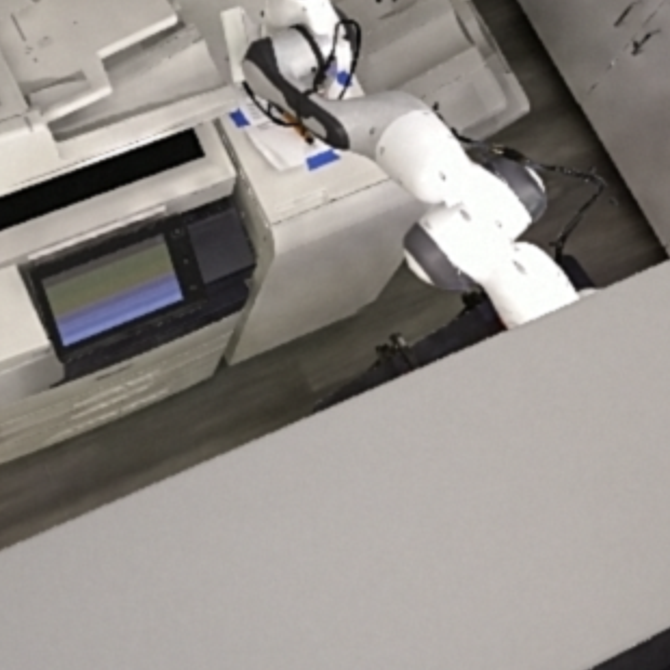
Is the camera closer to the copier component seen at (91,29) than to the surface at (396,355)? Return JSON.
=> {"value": true}
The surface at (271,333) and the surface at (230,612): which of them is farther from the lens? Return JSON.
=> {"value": "surface at (271,333)"}
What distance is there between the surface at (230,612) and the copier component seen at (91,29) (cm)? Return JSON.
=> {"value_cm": 149}
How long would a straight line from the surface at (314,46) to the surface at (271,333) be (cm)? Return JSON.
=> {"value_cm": 111}
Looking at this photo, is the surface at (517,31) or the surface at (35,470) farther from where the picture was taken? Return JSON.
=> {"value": "surface at (517,31)"}
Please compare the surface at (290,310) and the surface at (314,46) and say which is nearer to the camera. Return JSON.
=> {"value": "surface at (314,46)"}
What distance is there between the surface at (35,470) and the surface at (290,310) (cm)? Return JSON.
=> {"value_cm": 76}
